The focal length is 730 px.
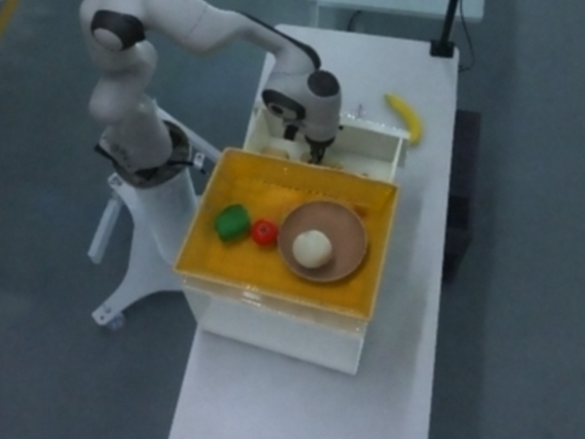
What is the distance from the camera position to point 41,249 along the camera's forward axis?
2.84 meters

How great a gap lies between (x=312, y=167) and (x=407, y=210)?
475mm

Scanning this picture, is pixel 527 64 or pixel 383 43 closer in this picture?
pixel 383 43

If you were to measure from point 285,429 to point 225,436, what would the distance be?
14.4 centimetres

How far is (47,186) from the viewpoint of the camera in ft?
9.74

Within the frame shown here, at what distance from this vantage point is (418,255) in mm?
1990

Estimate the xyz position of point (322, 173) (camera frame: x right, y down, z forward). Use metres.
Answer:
(0.068, -0.107, 1.680)

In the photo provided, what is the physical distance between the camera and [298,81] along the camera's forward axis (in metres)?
1.56

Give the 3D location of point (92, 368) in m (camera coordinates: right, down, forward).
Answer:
(-0.716, 0.532, 2.634)

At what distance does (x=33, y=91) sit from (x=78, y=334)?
117.4 centimetres

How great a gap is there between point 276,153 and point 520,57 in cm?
176.5

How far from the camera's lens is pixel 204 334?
190.5cm

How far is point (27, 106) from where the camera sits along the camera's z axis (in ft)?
10.32

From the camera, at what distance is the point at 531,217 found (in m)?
2.86

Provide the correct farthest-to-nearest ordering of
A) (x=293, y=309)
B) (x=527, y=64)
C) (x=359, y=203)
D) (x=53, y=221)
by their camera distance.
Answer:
1. (x=527, y=64)
2. (x=53, y=221)
3. (x=359, y=203)
4. (x=293, y=309)

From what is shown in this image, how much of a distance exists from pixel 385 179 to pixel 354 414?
58.7 centimetres

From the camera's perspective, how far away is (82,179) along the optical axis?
9.773 feet

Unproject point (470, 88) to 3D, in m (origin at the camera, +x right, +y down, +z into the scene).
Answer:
(0.769, -0.566, 3.135)

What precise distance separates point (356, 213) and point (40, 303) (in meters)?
1.56

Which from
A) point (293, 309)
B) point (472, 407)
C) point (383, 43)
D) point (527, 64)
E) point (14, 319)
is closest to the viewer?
point (293, 309)

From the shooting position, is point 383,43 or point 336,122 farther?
point 383,43

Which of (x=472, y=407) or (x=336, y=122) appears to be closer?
(x=336, y=122)

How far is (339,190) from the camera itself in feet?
5.57
